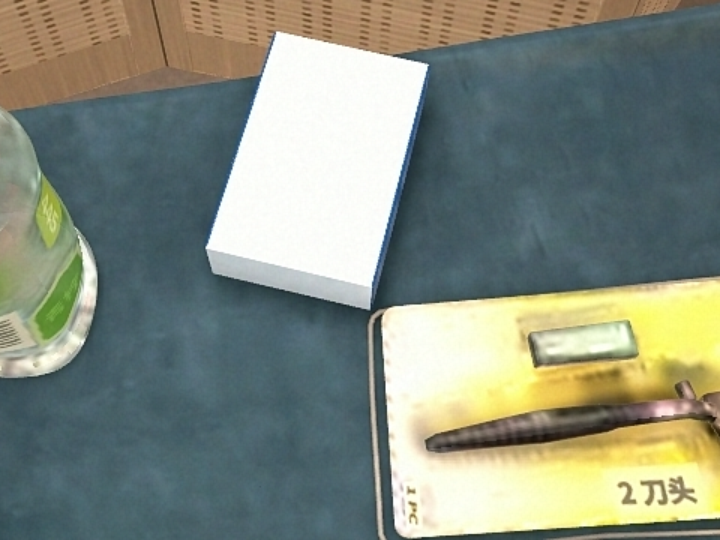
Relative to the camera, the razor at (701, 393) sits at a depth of 414 mm.
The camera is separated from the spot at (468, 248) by 439 mm.
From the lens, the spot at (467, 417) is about 408 mm away.
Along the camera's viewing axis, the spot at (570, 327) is 416 mm out.
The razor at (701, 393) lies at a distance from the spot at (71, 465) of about 240 mm.
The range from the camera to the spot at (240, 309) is 426 mm.
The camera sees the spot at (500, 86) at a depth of 468 mm.
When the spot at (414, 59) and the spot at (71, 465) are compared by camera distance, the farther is the spot at (414, 59).
